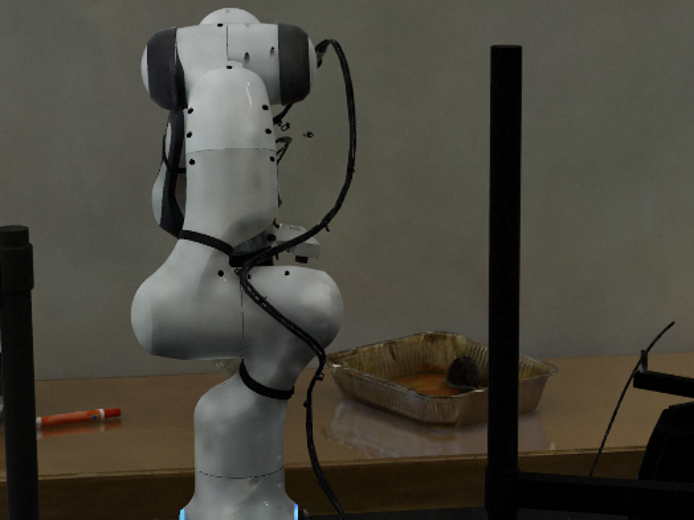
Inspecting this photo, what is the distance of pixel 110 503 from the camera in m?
2.989

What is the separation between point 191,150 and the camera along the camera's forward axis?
8.466 feet

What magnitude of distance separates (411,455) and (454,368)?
395mm

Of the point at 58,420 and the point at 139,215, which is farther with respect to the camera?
the point at 139,215

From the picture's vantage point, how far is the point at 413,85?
3503 millimetres

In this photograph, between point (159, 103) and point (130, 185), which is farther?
point (130, 185)

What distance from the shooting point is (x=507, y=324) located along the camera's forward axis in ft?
7.842

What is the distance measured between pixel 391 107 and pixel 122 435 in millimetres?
736

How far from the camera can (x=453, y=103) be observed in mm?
3517

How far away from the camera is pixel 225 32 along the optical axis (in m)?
2.662

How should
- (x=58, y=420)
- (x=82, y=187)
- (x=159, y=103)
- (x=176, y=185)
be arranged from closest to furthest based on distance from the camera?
(x=159, y=103) → (x=176, y=185) → (x=58, y=420) → (x=82, y=187)

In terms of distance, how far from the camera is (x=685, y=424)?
2.763 m

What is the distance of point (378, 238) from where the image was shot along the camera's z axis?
3.545 meters

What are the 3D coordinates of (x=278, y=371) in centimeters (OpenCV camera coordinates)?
(-8.2, 13.4, 256.5)

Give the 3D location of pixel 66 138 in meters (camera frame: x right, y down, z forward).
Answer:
(-0.451, -0.196, 3.446)

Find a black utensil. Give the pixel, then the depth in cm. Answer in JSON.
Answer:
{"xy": [466, 372], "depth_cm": 340.8}

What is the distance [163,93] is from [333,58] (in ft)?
2.811

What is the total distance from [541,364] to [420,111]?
0.492m
